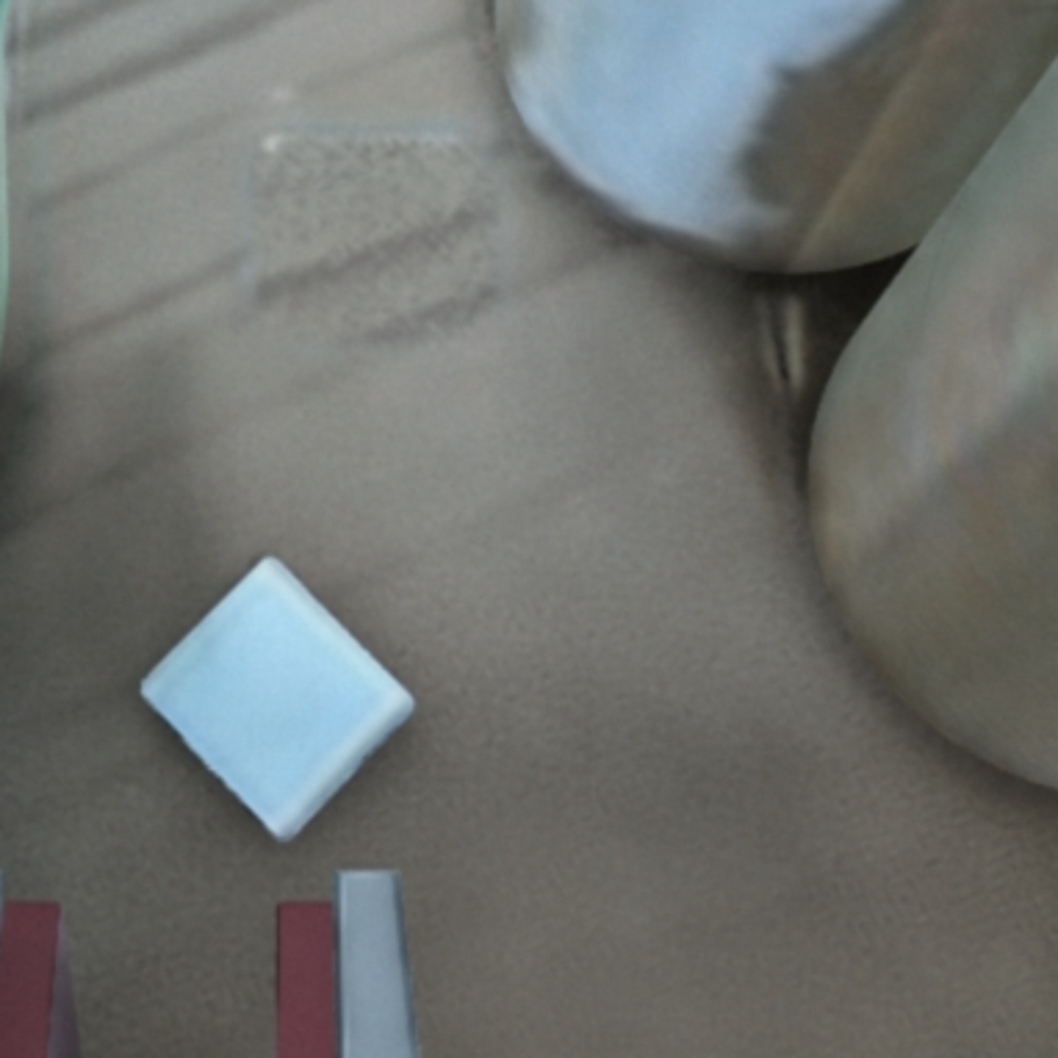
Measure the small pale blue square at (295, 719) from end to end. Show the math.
Real size ≈ 2.1 cm
Endpoints: (199, 623), (351, 775)
Size in pixels = √((351 − 199)² + (775 − 623)²) = 215 px
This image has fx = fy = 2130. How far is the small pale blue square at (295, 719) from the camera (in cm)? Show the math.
Distance = focal length × real size ÷ size in pixels = 2130 × 2.1 ÷ 215 = 20.8 cm
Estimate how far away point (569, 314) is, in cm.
22.7
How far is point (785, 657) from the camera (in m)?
0.216
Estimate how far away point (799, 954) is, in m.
0.208
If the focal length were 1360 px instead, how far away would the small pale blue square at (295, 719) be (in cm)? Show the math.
Distance = focal length × real size ÷ size in pixels = 1360 × 2.1 ÷ 215 = 13.3 cm
